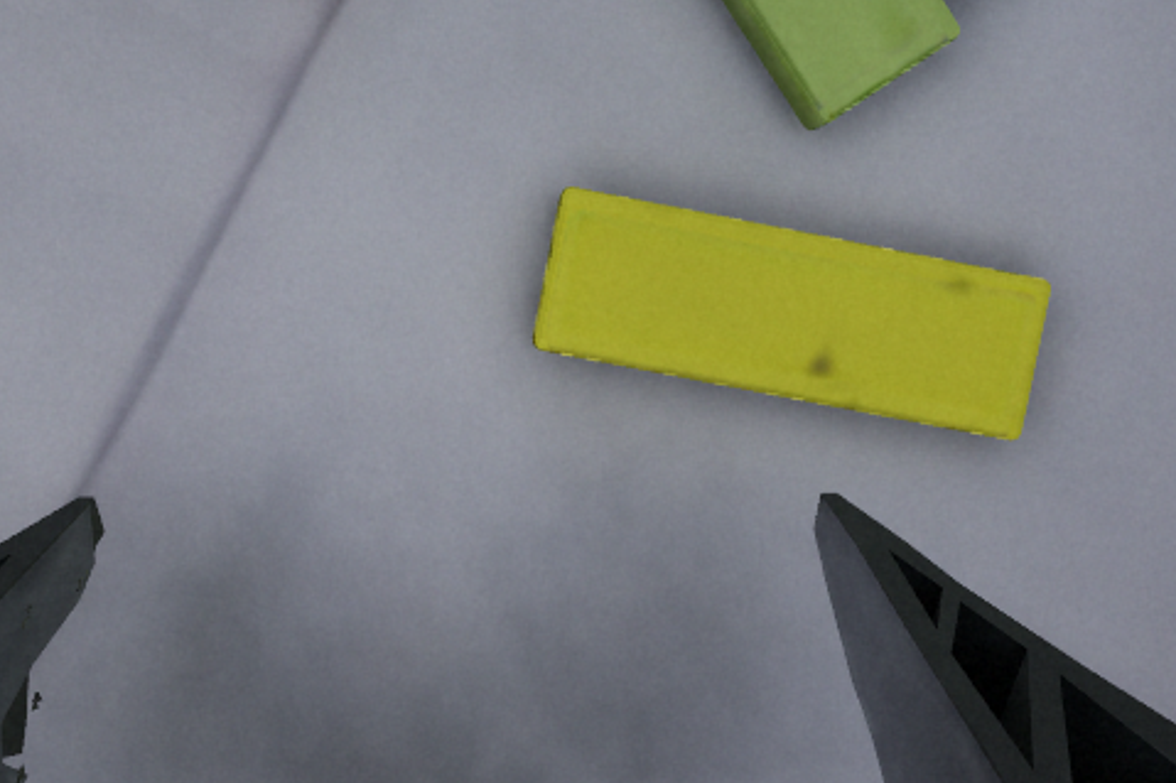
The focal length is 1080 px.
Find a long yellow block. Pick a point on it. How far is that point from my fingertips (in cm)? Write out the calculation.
Where the fingertips would meet: pixel (459, 512), depth ≈ 10.0 cm
Long yellow block: pixel (966, 344), depth ≈ 19.6 cm
Forward = object depth − fingertip depth = 19.6 − 10.0 = 9.6 cm
Right of the fingertips ≈ 8.5 cm
Down from the fingertips ≈ -1.3 cm
Straight-line distance = √(forward² + right² + down²) = √(9.6² + 8.5² + (-1.3)²) = 12.9 cm
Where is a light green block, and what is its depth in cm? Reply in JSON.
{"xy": [816, 23], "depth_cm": 19.3}
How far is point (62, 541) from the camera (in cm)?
9.2
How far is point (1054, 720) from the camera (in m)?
0.070
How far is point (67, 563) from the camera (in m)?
0.093
